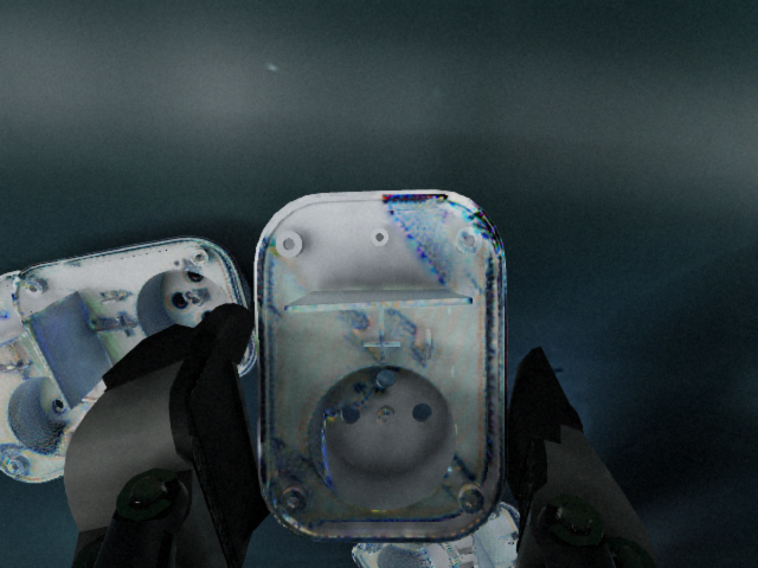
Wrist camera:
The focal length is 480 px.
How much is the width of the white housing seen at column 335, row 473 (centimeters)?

Best guess: 5.7 centimeters.

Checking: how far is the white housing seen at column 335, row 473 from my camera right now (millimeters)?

The white housing seen at column 335, row 473 sits about 120 millimeters away.

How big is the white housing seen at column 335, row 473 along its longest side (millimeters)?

Maybe 81 millimeters.

